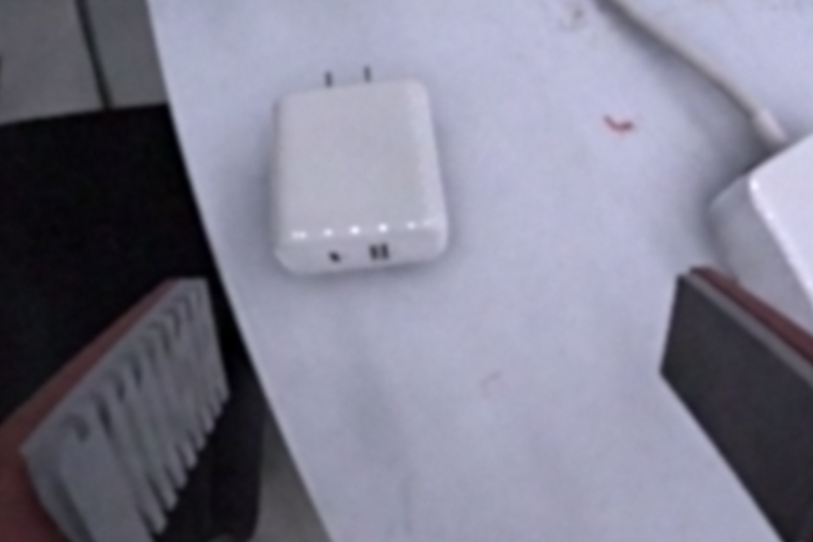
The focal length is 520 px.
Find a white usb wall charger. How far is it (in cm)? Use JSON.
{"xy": [391, 206], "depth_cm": 13.2}
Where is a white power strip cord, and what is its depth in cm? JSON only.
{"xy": [688, 54], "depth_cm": 16.8}
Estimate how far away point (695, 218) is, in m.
0.16
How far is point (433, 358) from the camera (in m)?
0.15
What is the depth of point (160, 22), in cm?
19.4
